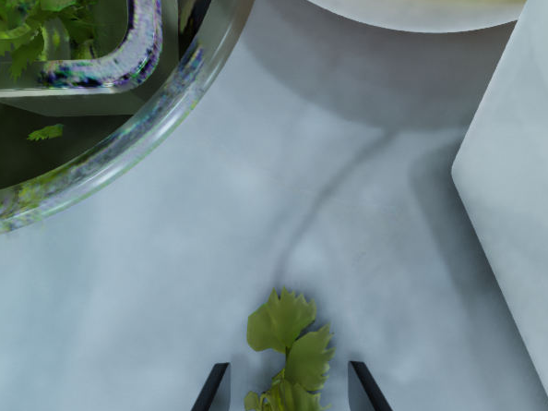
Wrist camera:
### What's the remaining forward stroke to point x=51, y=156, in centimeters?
4.7

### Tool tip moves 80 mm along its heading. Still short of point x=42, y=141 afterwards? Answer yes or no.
no

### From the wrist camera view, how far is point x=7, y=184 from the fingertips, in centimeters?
24.7

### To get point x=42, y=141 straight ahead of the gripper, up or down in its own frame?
up

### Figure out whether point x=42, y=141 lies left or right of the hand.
left

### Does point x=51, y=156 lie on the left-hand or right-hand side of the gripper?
left

